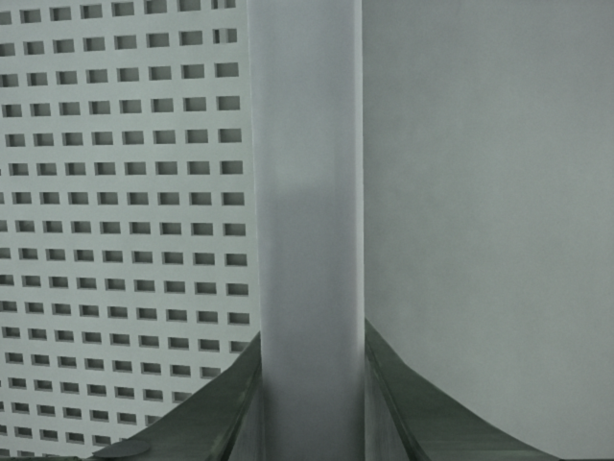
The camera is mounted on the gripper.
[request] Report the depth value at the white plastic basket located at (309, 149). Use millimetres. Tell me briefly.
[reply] Estimated at 91 mm.
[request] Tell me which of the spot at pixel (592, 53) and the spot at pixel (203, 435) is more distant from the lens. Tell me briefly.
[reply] The spot at pixel (592, 53) is deeper.
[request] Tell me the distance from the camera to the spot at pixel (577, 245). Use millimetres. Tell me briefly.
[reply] The camera is 190 mm from the spot at pixel (577, 245).
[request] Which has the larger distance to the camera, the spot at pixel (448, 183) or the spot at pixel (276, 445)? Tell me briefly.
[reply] The spot at pixel (448, 183) is the more distant one.
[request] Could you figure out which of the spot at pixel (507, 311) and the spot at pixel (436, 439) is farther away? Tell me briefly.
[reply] The spot at pixel (507, 311).
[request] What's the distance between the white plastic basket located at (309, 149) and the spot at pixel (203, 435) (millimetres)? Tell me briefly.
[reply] 45 mm or so.
